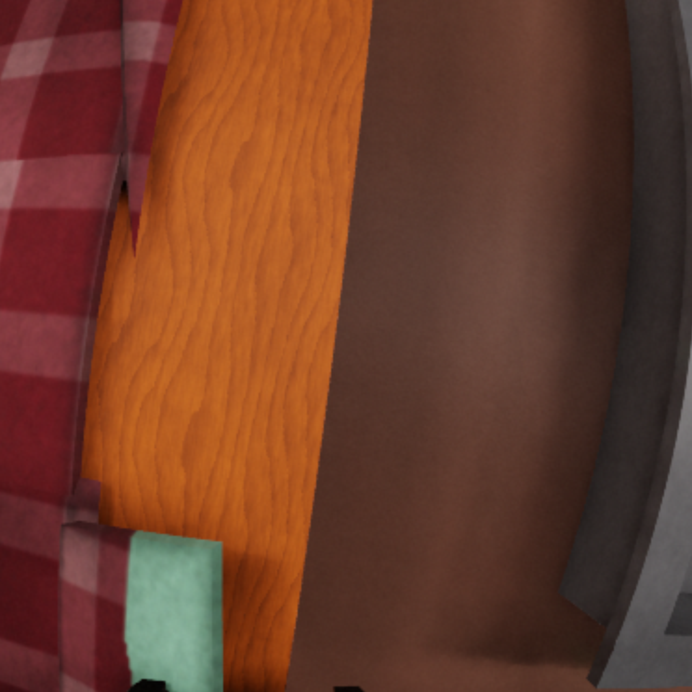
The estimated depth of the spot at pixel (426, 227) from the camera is twenty-two centimetres.
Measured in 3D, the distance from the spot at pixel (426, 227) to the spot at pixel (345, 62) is eleven centimetres.
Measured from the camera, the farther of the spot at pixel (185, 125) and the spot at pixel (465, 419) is the spot at pixel (465, 419).
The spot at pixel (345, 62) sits twelve centimetres from the camera.
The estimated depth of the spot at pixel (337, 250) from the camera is twelve centimetres.
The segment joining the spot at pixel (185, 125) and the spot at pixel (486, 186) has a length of fifteen centimetres.
